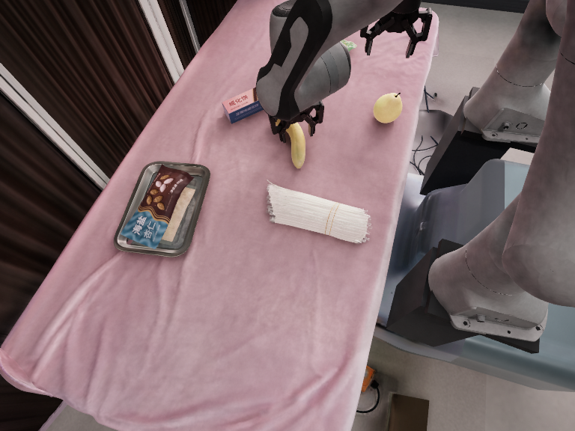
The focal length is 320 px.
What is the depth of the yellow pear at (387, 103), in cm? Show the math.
True span ≈ 7.3 cm
Edges: (387, 93), (387, 122)
Span in pixels = 122 − 93 = 29 px
Depth = focal length × true span / span in pixels = 320 × 7.3 / 29 = 80.6 cm
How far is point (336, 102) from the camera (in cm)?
94.0
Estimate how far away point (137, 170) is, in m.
0.86
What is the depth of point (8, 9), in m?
0.58
